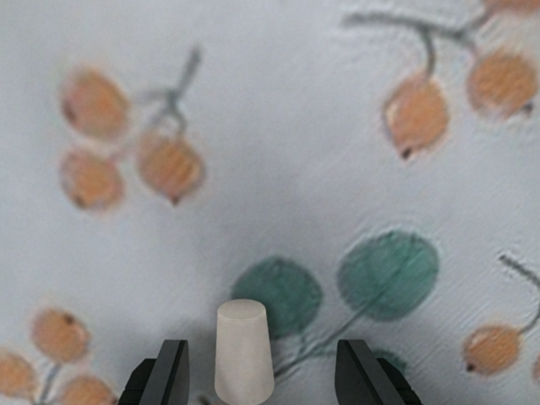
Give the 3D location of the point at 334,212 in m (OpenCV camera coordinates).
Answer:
(0.021, 0.003, 0.100)

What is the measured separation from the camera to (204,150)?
0.090m

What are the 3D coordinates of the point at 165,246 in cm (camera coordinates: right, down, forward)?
(-3.6, 1.5, 9.5)

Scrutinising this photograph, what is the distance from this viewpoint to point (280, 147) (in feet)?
0.305

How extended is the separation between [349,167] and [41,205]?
0.102 metres

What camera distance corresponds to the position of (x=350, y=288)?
0.348 ft

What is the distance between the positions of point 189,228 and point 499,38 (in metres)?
0.111

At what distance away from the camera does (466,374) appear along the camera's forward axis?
118 mm

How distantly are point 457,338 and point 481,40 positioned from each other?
3.97 inches

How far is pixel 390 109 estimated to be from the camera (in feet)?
0.311

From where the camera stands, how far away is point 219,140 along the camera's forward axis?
9.0 cm

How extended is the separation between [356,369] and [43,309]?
10.5 centimetres

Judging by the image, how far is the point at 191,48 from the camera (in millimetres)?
84

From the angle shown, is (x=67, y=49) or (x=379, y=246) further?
(x=379, y=246)

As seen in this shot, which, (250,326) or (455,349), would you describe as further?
(455,349)

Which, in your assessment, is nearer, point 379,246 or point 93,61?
point 93,61

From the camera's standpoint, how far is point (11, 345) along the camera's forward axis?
96 mm

